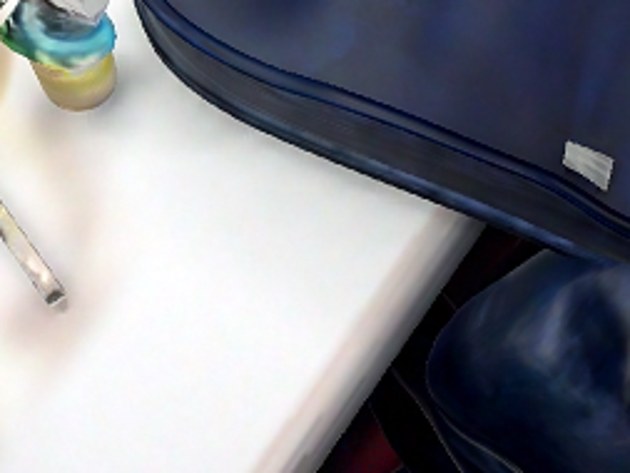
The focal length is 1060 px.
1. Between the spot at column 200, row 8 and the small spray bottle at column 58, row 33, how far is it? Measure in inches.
The distance is about 3.1 in.
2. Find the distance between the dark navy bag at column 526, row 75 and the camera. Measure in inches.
I'd estimate 22.4 in.
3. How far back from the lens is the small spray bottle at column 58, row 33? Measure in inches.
It's about 21.9 in away.
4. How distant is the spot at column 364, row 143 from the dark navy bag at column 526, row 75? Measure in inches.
Best guess: 3.8 in.
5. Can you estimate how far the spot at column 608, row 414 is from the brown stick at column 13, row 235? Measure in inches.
14.1 in or so.
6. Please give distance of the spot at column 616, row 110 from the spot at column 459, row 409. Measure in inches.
Best guess: 8.0 in.
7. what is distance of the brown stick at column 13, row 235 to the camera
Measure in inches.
Roughly 24.5 in from the viewpoint.
